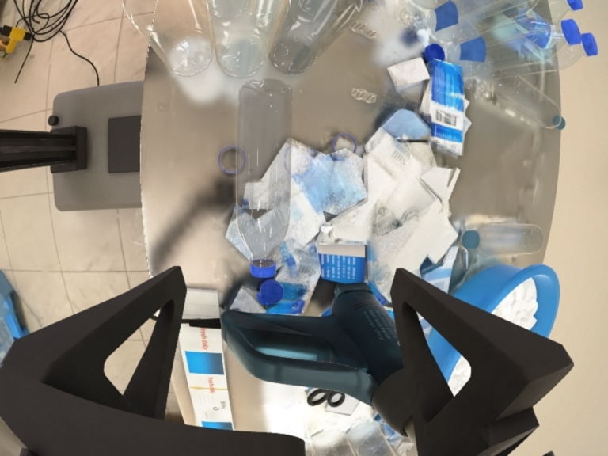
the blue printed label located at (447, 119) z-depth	13.6 inches.
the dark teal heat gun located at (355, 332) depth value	11.1 inches.
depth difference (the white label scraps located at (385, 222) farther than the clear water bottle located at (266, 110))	4.1 inches.
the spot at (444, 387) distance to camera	3.4 inches.
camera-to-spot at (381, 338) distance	10.1 inches.
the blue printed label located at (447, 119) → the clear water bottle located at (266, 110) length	10.0 inches.
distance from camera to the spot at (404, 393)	7.5 inches.
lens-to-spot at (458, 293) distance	16.5 inches.
